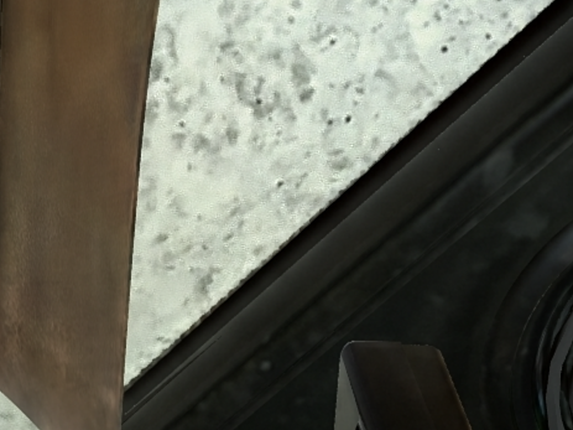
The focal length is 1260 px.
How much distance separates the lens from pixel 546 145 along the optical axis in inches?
18.73

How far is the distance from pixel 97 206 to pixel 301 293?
30.7 cm

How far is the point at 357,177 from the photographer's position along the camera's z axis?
53.2 cm

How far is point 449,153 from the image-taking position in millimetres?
492

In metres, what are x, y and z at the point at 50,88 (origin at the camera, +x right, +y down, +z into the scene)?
(-0.040, -0.021, 0.212)

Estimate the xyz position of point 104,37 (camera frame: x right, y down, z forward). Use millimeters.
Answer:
(-28, -27, 193)

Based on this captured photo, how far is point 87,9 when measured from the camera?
198mm

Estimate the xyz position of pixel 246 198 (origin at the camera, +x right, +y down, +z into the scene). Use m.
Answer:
(-0.017, -0.007, 0.532)

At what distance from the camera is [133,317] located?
0.55m

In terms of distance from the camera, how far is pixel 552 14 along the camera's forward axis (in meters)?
0.51

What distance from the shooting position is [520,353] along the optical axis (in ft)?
1.73

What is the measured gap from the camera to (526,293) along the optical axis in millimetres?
510

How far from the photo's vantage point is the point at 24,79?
21.8 cm
